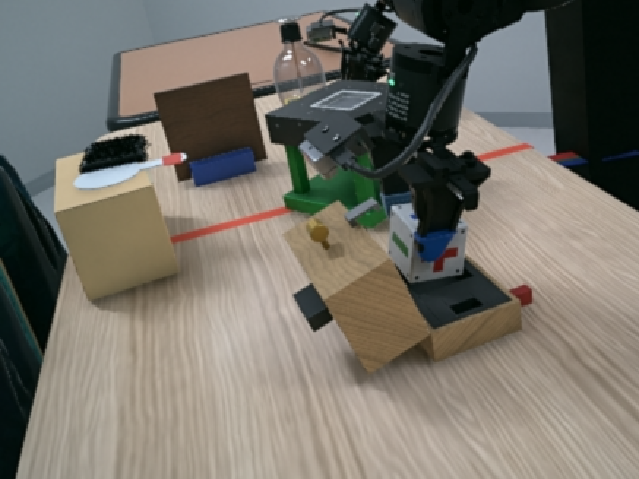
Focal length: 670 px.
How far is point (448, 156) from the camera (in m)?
0.474
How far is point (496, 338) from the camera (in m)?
0.514
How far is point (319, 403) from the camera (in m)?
0.480
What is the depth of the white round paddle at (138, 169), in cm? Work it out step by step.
True span ~ 10.8 cm
Endpoints: (74, 185), (184, 159)
Span in pixels = sqrt((184 - 74)**2 + (185 - 159)**2) = 113 px
Depth = focal length * true span / span in pixels = 670 * 10.8 / 113 = 64.0 cm
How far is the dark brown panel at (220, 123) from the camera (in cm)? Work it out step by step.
True span ~ 12.3 cm
Endpoints: (165, 137), (257, 114)
Span in pixels = sqrt((257 - 165)**2 + (137 - 114)**2) = 95 px
Depth = focal length * true span / span in pixels = 670 * 12.3 / 95 = 86.7 cm
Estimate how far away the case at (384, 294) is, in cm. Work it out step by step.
True span ~ 17.1 cm
Endpoints: (283, 237), (476, 346)
Span in pixels = sqrt((476 - 283)**2 + (346 - 237)**2) = 222 px
Depth = focal length * true span / span in pixels = 670 * 17.1 / 222 = 51.6 cm
